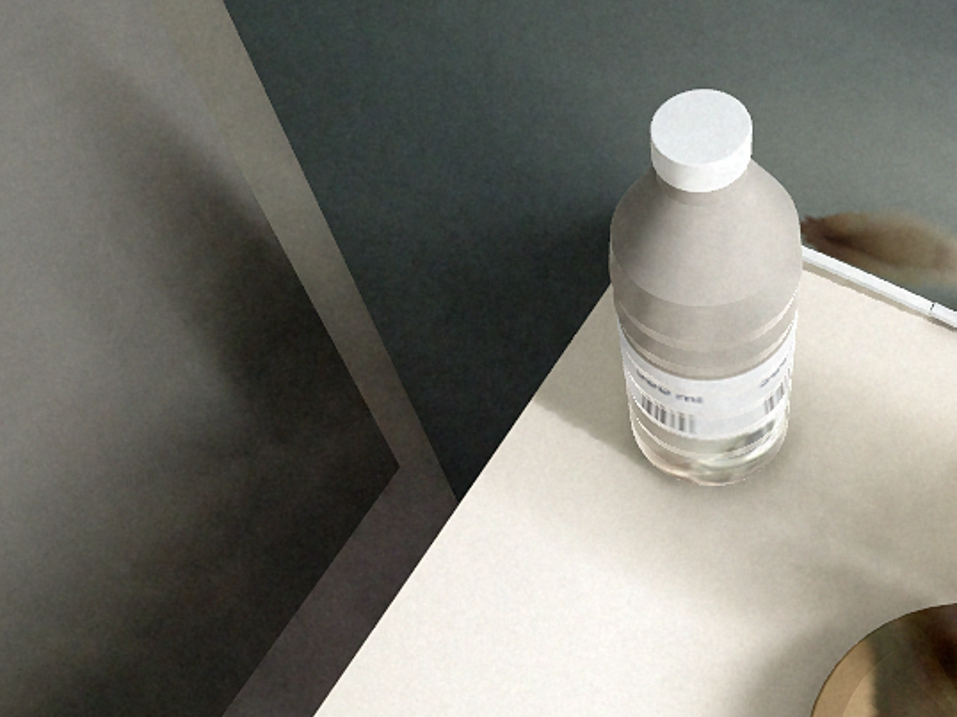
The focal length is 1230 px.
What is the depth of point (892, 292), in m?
0.540
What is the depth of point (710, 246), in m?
0.388
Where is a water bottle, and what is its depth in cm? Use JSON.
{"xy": [723, 255], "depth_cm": 39.0}
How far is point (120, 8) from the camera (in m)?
0.774
